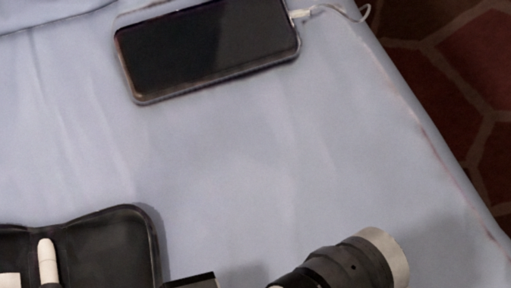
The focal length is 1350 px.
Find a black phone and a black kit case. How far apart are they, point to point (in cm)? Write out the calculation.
Black phone: pixel (235, 31), depth ≈ 129.6 cm
Black kit case: pixel (112, 276), depth ≈ 119.4 cm
Difference across the image ≈ 26.3 cm
Depth difference = 129.6 - 119.4 = 10.2 cm
Total distance = √(difference across the image² + depth difference²) = √(26.3² + 10.2²) = 28.2 cm
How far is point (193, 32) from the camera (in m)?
1.29
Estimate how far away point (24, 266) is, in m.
1.20
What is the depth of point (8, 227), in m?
1.20
